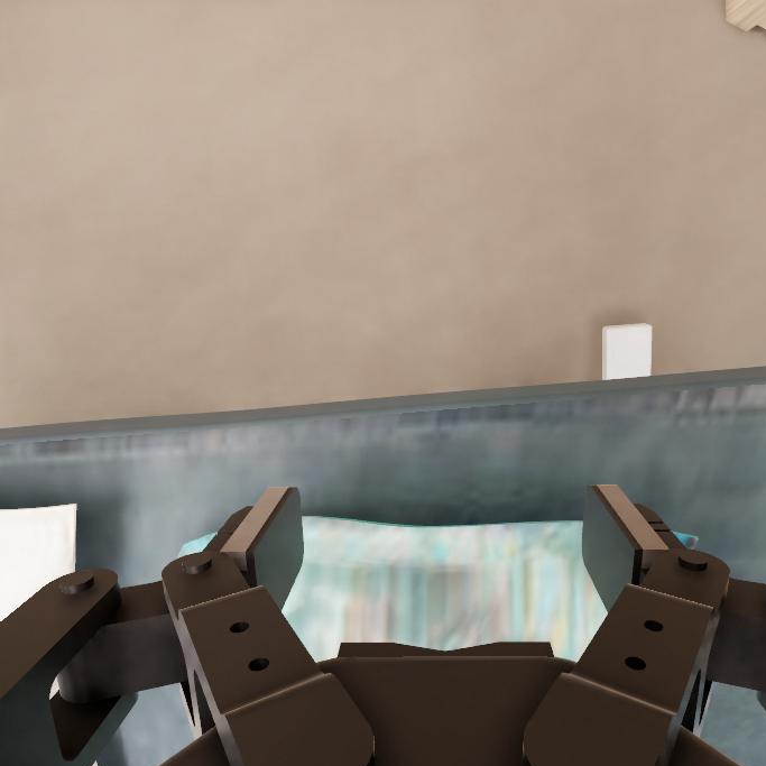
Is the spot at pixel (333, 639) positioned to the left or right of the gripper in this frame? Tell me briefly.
Should be left.
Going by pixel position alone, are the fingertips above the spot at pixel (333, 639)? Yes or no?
Yes.
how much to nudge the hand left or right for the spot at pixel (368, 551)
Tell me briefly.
Approximately 24 millimeters left.
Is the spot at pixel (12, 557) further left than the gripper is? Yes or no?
Yes
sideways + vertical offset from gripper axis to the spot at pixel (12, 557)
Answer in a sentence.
To center the spot at pixel (12, 557) on the tool axis, the gripper moves 137 millimeters left and 28 millimeters down.
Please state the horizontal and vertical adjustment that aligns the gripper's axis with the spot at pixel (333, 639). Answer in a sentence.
The gripper should go 35 millimeters left and 56 millimeters down.
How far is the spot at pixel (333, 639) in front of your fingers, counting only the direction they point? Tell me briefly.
The spot at pixel (333, 639): 26 millimeters.
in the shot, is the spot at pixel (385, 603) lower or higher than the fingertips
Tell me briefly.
In the shot, the spot at pixel (385, 603) appears lower than the fingertips.
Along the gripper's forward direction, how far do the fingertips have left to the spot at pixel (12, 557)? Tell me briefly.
28 millimeters in the pointing direction.
